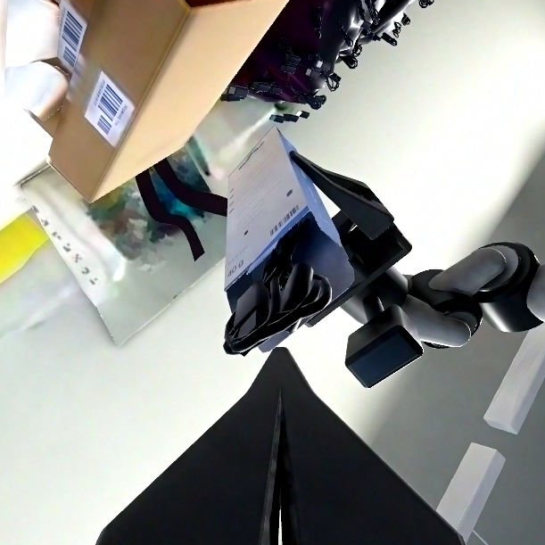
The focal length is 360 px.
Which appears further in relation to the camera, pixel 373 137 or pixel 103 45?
pixel 373 137

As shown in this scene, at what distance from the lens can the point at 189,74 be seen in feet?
1.149

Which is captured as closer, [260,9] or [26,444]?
[260,9]

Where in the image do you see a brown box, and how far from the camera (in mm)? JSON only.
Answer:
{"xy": [175, 74], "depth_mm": 324}

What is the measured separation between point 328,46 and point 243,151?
13.25 inches

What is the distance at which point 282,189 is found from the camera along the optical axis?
0.679 feet

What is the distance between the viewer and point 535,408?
123.1 centimetres

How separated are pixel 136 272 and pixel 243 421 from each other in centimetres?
73.1

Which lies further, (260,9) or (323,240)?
(260,9)

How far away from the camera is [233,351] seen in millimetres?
123

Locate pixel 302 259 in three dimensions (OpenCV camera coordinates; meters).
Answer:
(0.016, -0.007, 0.188)

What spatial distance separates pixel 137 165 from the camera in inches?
18.34

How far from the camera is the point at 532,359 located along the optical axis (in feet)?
2.562

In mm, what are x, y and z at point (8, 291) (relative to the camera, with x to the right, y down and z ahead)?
(-501, 36, 677)

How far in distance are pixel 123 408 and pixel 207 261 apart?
13.82 inches

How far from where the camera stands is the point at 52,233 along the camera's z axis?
0.637 meters

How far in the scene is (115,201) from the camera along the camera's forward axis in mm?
705

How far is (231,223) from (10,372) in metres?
0.664

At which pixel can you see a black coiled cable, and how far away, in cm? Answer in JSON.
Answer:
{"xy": [267, 308], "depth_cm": 13.4}
